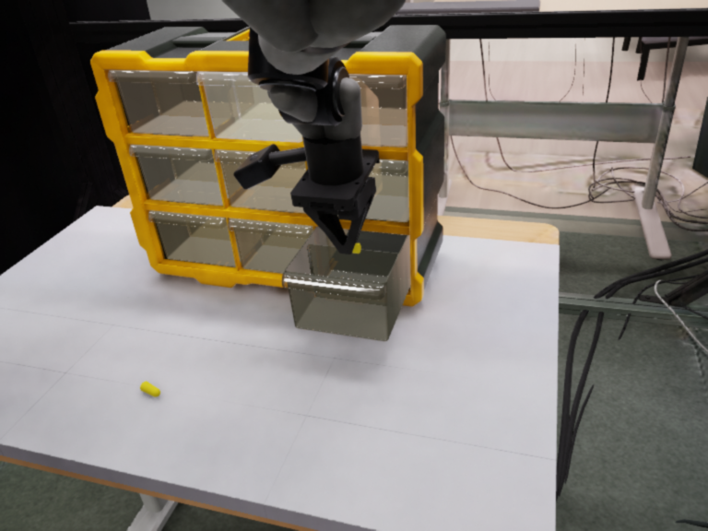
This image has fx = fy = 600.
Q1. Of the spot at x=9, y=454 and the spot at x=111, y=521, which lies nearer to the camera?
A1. spot at x=9, y=454

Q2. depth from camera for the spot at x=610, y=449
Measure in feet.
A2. 4.4

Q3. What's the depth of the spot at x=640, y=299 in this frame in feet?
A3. 5.6

